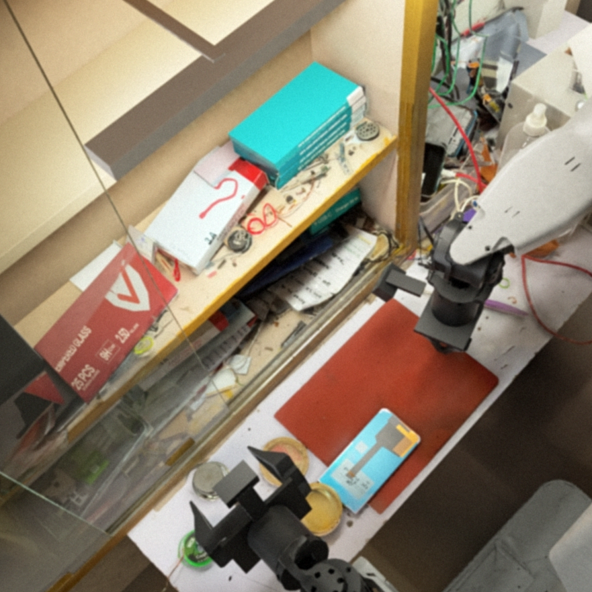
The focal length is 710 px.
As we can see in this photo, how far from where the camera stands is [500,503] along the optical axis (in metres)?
1.579

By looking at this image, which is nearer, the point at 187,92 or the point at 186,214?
the point at 187,92

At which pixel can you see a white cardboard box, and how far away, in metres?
(193, 214), 0.843 metres

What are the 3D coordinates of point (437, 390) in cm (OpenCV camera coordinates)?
(19.5, 13.1, 98.5)

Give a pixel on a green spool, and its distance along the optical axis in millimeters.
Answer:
(189,545), 906 millimeters

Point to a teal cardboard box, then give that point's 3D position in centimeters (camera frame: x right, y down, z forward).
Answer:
[308, 113], at (1.5, -21.6, 84.5)

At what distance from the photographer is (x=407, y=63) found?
0.772 m

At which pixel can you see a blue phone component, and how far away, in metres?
(349, 475), 0.932 metres

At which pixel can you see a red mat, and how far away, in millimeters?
(345, 408), 984 millimeters

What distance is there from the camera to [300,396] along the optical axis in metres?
0.998

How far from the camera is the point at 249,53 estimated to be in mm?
486

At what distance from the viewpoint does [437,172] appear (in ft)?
3.469

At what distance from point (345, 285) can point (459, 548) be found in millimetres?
800

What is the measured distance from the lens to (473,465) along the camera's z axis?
1.625 metres

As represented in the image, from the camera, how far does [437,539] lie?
5.100 ft

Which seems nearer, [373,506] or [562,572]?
[562,572]

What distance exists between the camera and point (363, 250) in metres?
1.056

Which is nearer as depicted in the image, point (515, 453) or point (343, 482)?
point (343, 482)

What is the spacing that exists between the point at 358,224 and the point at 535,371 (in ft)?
2.770

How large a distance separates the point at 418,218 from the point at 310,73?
27.3cm

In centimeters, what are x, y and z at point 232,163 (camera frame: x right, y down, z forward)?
(-7.8, -16.1, 87.0)

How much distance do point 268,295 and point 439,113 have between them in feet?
1.231
